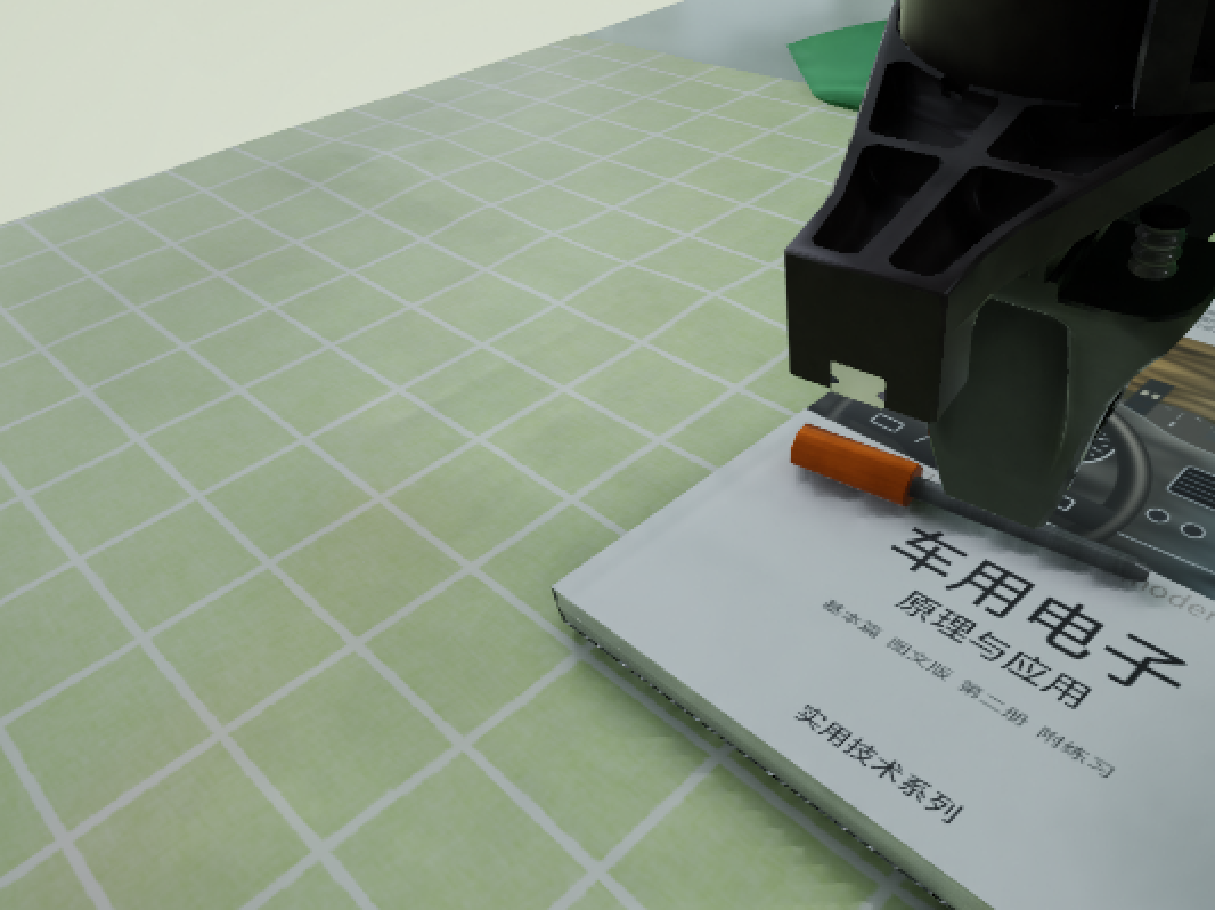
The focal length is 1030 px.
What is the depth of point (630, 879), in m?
0.218
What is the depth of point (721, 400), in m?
0.353
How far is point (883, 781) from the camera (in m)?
0.210
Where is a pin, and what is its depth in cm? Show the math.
Location: (858, 457)
Opposite edges: (793, 441), (1148, 574)
Size in pixels = √((1148 − 793)² + (574 − 441)²) = 379 px
Actual size ≈ 9.3 cm
Depth = focal length × actual size / size in pixels = 1030 × 9.3 / 379 = 25.3 cm
